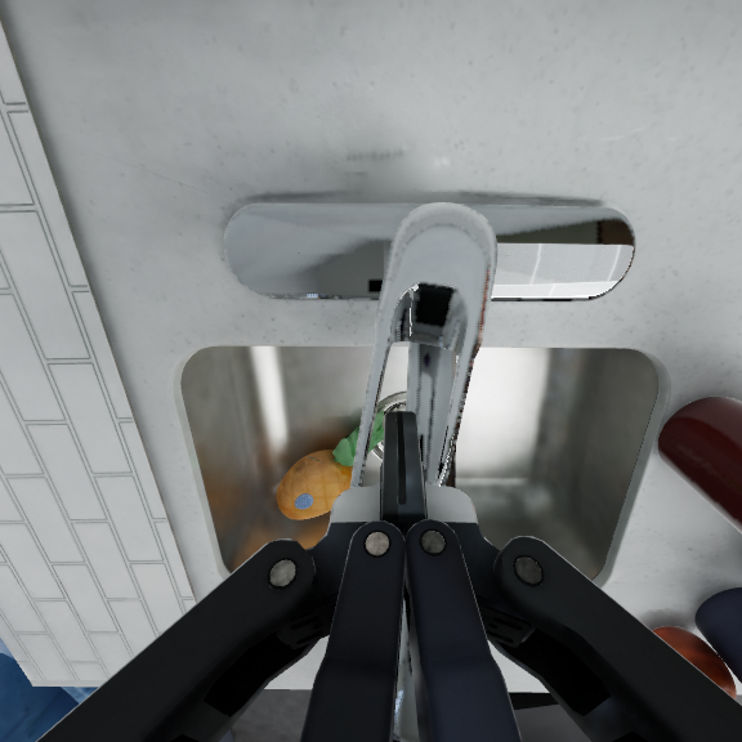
Question: Work out how far the gripper fingertips are from the chrome faucet seen at (442,259).
A: 9.0 cm B: 6.3 cm
Answer: B: 6.3 cm

Question: Left/right offset of pixel (72,379) with respect to the end effector?
A: 23.9 cm right B: 23.9 cm left
Answer: B: 23.9 cm left

Question: What's the distance from my viewpoint to pixel (72,379)?
A: 23.9 cm B: 50.2 cm C: 11.4 cm D: 5.4 cm
Answer: A: 23.9 cm

Question: How far are the gripper fingertips from pixel (27,112)?
A: 51.2 cm B: 27.7 cm
Answer: B: 27.7 cm

